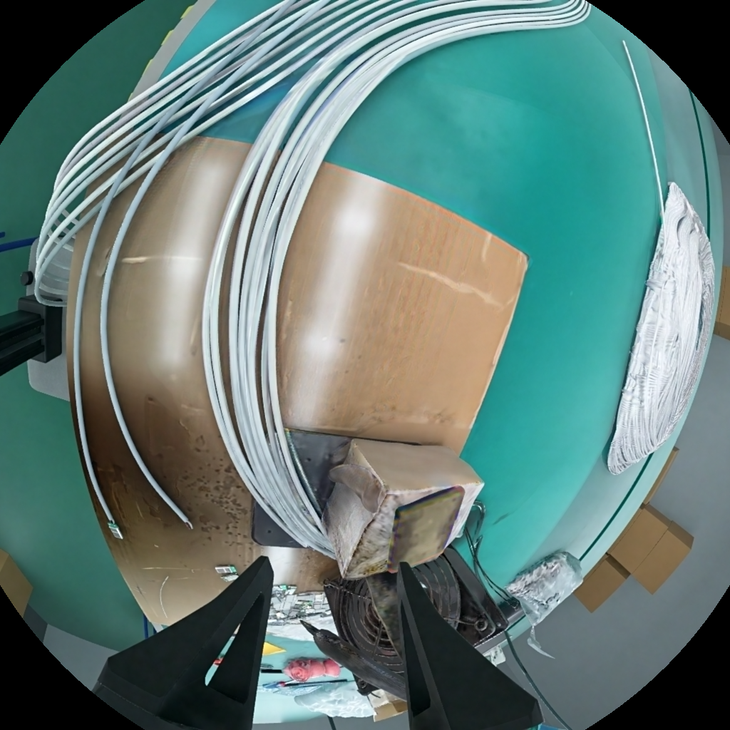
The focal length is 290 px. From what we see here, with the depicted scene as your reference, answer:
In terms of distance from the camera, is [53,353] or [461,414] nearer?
[461,414]

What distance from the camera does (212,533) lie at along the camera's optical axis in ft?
0.56

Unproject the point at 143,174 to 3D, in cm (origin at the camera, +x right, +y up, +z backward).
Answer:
(-10.8, 9.3, -9.3)

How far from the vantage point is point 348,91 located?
0.10 m

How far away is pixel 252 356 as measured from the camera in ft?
0.44

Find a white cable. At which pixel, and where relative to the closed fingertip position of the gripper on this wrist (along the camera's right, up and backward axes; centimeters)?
(249, 63), offset (-4.2, 22.1, 1.8)

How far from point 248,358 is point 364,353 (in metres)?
0.06

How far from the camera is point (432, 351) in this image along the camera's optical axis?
17.2 cm

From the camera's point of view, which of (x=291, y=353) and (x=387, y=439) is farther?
(x=387, y=439)

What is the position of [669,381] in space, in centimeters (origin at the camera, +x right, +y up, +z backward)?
(39.8, -2.1, -23.5)

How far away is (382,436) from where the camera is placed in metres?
0.18

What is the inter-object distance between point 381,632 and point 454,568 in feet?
0.25

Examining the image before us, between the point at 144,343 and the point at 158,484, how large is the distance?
0.09 meters

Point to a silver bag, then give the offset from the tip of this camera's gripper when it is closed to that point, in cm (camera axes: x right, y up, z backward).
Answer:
(563, 570), offset (44.2, -36.5, -32.6)

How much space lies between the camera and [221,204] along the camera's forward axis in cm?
11.2

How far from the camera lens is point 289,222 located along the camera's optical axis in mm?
116

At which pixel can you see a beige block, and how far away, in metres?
(361, 505), 0.148 metres

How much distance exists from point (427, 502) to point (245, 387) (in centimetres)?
10.7

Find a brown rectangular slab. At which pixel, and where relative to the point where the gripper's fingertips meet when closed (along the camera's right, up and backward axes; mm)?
(409,536), offset (36, -11, -41)

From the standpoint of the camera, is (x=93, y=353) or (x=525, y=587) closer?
(x=93, y=353)

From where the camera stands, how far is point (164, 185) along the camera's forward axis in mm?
99
